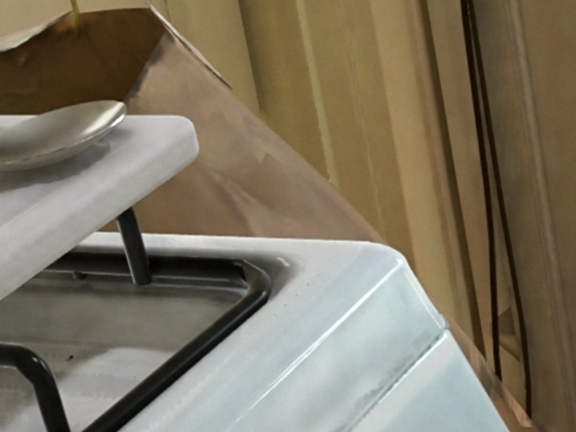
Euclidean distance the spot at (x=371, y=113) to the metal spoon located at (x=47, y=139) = 4.2 ft
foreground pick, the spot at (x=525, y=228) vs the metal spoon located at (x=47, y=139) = the metal spoon located at (x=47, y=139)
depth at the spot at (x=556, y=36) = 6.4 ft
